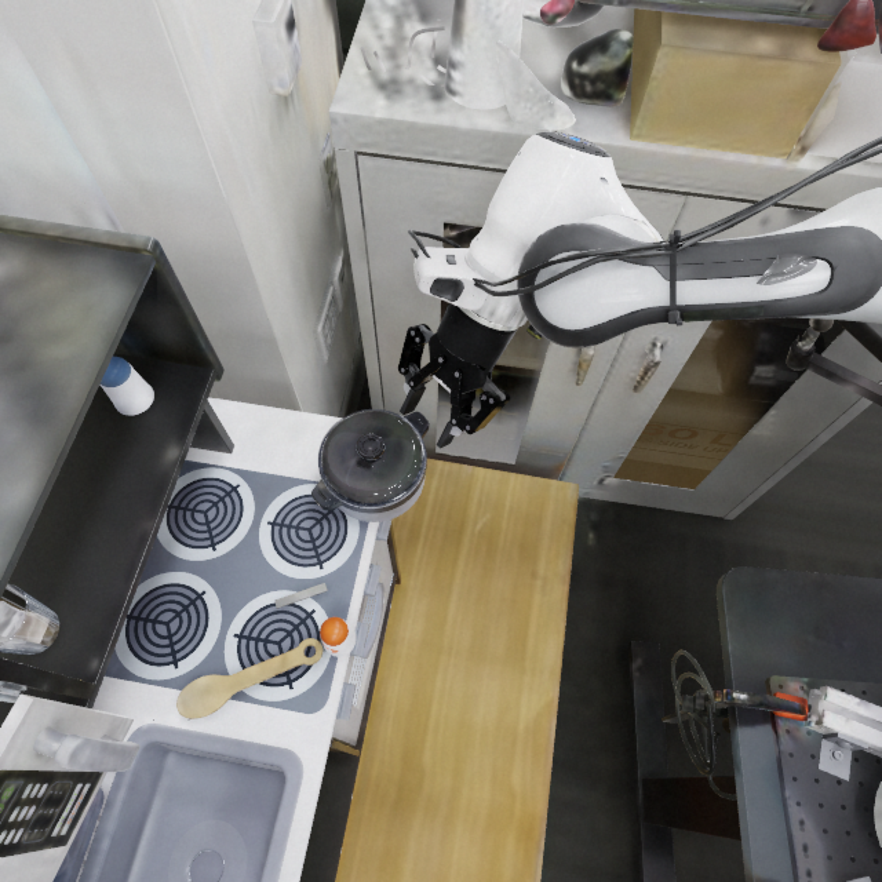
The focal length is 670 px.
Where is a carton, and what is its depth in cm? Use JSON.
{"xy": [686, 73], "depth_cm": 71.9}
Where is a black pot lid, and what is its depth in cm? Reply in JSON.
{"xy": [385, 441], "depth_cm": 76.4}
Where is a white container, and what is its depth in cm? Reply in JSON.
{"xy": [132, 401], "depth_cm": 61.0}
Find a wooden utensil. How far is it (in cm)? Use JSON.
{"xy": [204, 696], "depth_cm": 70.5}
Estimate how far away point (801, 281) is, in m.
0.47
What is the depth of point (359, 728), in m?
1.09
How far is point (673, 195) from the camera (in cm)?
85.0
